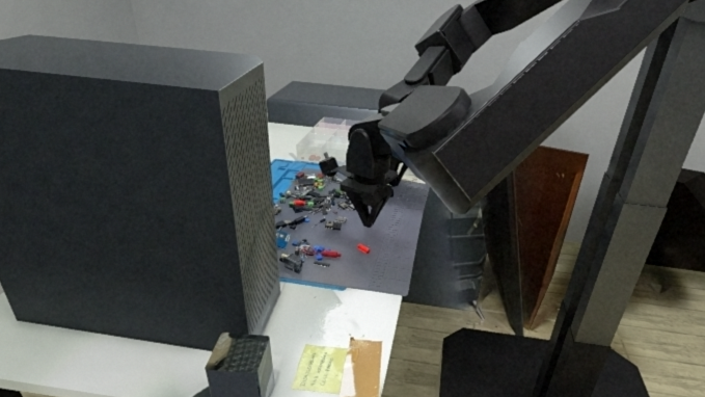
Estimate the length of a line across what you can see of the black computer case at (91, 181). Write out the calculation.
Physical span ≈ 38.0 cm
Endpoints: (81, 39), (103, 334)
Apparent span = √((103 - 81)² + (334 - 39)²) = 296 px
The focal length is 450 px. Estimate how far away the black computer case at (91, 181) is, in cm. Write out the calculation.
Depth = focal length × physical span / apparent span = 450 × 38.0 / 296 = 57.8 cm
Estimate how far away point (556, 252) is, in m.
1.683
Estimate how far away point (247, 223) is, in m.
0.543
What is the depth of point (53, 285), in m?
0.591
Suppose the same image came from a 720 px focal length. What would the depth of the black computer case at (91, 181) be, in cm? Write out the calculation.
Depth = focal length × physical span / apparent span = 720 × 38.0 / 296 = 92.4 cm
